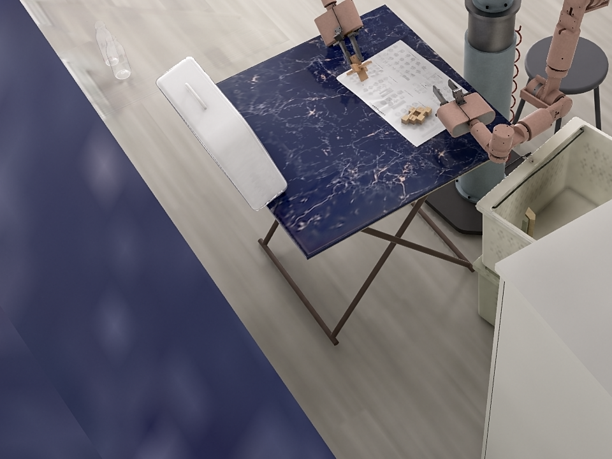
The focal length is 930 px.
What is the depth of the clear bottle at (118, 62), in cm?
432.7
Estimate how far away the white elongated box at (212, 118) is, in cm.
269.4
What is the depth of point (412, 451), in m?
3.126
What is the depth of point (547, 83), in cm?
278.1
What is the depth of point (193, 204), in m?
3.829
